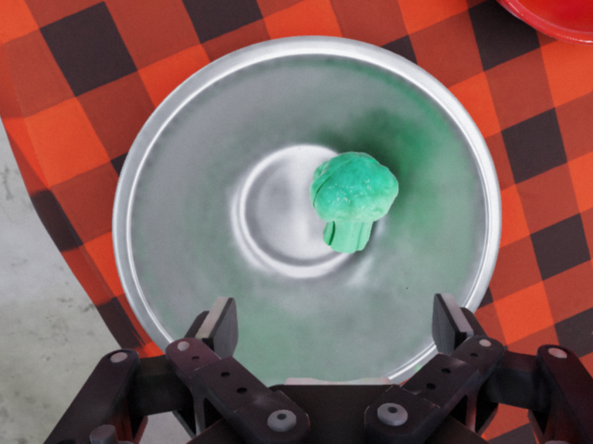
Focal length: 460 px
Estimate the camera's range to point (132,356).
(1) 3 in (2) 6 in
2
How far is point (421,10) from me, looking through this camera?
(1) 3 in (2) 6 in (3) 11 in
3
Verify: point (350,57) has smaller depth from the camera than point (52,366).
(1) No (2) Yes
2
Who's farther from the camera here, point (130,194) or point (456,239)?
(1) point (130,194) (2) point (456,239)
2
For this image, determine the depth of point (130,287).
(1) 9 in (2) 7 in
1
